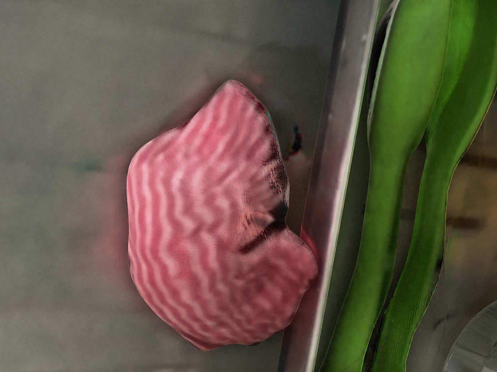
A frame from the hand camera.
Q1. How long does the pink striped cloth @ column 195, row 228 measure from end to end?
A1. ~101mm.

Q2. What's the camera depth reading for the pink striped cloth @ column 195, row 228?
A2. ~219mm.

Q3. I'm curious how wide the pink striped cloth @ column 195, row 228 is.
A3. ~69mm.

